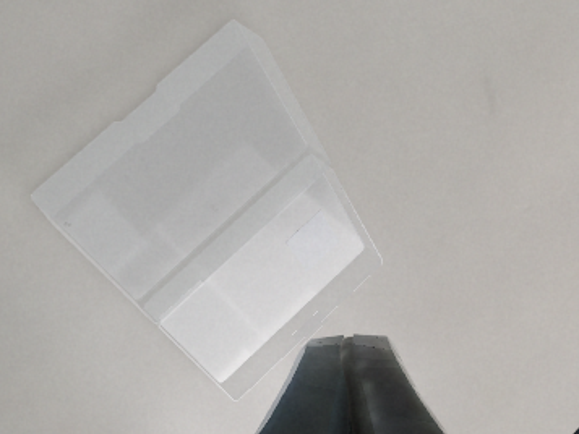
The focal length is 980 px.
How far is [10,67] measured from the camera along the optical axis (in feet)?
1.139

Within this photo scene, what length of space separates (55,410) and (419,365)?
270 millimetres

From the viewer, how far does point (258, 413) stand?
1.832ft

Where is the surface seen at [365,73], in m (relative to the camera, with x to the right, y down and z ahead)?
(0.036, -0.068, 0.461)

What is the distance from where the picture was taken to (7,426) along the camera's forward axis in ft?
1.447

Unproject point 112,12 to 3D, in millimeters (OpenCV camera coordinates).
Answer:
(-65, -75, 360)

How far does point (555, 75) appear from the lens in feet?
1.835

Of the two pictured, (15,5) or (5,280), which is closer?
(15,5)

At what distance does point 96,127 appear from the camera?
38.3 centimetres

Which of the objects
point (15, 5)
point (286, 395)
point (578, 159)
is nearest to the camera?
point (286, 395)

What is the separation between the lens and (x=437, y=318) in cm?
62.5

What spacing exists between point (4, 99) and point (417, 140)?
233mm

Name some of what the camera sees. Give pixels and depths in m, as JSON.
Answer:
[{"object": "clear case", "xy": [200, 204], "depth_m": 0.438}]

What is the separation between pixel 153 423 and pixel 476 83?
245 millimetres

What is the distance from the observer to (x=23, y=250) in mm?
394

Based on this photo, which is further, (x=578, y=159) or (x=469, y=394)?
(x=469, y=394)

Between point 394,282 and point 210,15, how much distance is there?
23.8cm

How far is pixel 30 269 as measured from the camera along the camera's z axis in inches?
15.79
